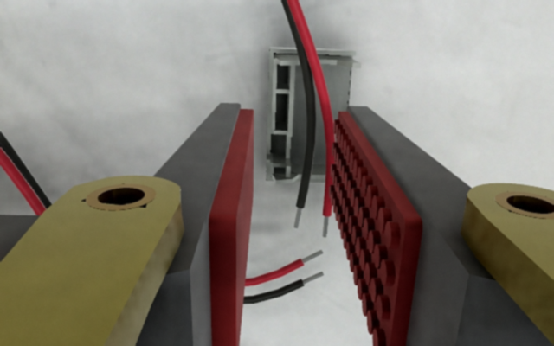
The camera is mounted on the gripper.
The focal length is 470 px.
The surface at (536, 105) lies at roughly 15 centimeters from the camera.
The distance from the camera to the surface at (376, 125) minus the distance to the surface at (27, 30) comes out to -5 centimeters.
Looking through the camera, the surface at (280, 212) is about 16 centimeters away.
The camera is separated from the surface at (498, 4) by 14 centimeters.
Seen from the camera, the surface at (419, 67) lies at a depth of 14 centimeters.
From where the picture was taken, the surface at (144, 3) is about 14 centimeters away.
